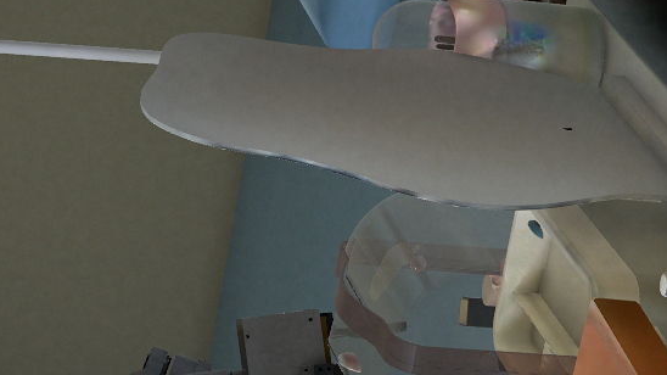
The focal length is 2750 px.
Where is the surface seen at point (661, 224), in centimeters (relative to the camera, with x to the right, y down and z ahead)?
(31.4, 3.6, 263.9)

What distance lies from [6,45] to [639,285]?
1.15 metres

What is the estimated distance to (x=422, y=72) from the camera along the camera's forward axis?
109.97 inches

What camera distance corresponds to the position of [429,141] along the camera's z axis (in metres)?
2.60

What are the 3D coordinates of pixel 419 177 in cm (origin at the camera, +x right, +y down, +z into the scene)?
(7.8, -0.9, 250.9)

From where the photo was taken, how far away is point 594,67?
291.4cm

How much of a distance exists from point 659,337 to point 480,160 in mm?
472

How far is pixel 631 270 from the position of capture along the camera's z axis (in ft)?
8.21

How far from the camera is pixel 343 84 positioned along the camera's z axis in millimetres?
2710

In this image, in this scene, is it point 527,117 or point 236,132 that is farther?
point 527,117

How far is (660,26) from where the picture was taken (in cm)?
293.7

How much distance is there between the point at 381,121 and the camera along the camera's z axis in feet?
8.63

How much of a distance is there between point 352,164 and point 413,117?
171 millimetres

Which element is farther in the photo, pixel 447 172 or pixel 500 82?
pixel 500 82

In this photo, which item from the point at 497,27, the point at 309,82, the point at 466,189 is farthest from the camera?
the point at 497,27

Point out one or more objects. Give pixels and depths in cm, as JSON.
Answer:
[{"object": "clear domed container", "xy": [432, 22], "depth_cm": 288.0}, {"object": "pink band", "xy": [487, 15], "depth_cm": 289.3}, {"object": "table mirror", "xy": [390, 118], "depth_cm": 264.3}]

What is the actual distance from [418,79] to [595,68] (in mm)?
243

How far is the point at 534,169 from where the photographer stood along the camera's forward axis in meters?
2.59
